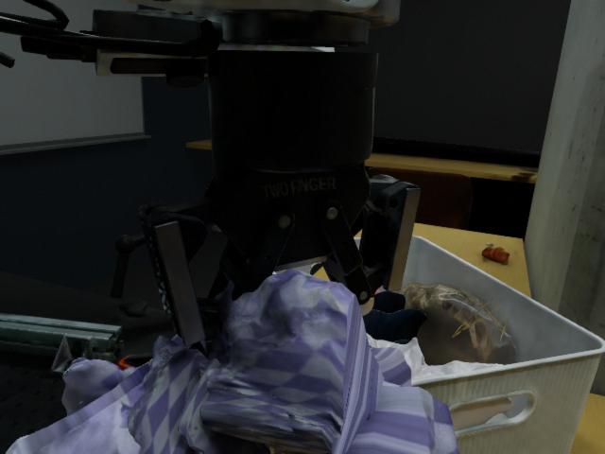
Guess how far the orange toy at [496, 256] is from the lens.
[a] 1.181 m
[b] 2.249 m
a

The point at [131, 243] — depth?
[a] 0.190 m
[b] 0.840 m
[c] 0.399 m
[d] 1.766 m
b

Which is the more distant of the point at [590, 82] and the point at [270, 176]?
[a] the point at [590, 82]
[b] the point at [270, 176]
a

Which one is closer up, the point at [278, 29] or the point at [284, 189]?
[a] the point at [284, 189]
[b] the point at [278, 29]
b

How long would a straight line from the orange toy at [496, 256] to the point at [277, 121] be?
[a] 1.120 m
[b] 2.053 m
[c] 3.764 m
a

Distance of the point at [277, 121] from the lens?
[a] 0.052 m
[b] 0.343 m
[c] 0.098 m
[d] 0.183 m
d

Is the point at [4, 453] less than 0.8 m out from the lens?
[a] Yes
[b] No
a

